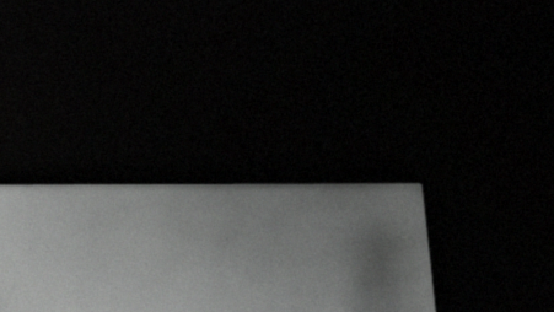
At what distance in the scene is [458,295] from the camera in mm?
135

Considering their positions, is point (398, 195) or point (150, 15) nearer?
point (398, 195)

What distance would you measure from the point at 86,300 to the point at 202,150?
0.057 meters

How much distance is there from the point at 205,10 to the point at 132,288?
0.326ft

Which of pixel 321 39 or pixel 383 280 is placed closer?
pixel 383 280

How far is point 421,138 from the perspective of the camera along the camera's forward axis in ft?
0.492

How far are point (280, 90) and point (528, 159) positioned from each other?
84 millimetres

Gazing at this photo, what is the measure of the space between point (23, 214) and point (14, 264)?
1.5 centimetres

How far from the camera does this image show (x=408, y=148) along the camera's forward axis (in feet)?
0.488

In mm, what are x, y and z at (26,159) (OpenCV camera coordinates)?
(-83, 1, 143)

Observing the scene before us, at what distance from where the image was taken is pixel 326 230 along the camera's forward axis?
133 millimetres

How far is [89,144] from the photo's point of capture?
5.71 inches

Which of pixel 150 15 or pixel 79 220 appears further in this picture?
pixel 150 15

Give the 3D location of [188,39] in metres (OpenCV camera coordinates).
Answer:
(-0.032, -0.041, 0.158)

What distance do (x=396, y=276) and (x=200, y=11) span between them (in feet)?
0.368

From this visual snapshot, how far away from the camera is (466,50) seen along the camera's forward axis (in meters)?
0.160

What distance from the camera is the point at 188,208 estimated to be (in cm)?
13.4

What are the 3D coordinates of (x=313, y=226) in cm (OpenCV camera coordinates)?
(1.1, 2.1, 13.3)

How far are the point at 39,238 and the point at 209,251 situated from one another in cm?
5.1

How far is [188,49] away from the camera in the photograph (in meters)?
0.157

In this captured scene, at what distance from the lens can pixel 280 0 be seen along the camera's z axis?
16.4 centimetres
